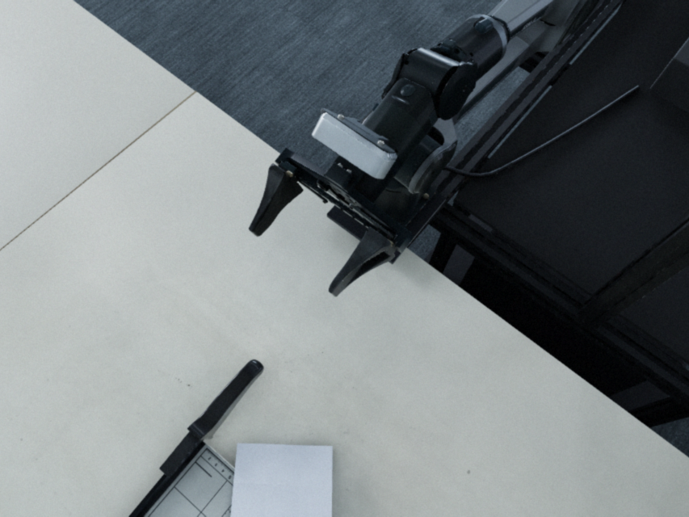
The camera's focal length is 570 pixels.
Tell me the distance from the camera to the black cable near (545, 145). Close to 83.7 cm.
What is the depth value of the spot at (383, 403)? About 68.3 cm.
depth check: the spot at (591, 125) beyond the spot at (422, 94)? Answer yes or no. yes
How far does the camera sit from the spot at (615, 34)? Roughly 94.7 cm.
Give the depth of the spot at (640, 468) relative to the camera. Around 66.2 cm.
